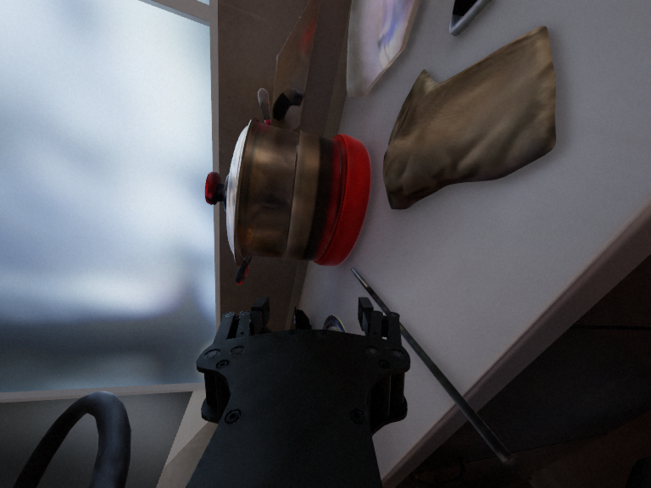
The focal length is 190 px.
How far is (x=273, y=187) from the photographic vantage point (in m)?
0.26

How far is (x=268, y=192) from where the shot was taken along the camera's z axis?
262mm

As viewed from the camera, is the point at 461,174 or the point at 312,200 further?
the point at 312,200

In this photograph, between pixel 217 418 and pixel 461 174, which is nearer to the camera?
pixel 217 418

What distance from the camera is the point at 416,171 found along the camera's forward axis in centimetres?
16.9

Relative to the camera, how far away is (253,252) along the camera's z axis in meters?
0.33

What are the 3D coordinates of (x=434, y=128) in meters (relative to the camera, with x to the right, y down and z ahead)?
(0.088, -0.093, 0.154)

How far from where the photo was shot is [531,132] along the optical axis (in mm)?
105

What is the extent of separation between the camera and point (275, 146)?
27.2 cm

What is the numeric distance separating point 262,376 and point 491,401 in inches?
11.45

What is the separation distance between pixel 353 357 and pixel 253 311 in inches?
3.21

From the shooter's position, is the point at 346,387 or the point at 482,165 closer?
the point at 346,387

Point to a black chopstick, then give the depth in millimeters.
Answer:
(469, 413), 117 millimeters

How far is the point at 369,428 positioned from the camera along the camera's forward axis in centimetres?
5.4

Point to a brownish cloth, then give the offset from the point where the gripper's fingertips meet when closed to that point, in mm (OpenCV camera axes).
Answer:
[488,113], offset (113, -135, -29)

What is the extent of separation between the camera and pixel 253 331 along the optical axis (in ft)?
0.39

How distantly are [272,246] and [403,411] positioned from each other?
0.889 feet

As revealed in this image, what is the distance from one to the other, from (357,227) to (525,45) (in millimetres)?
222

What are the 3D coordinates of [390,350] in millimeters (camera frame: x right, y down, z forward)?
(29, 48, 85)
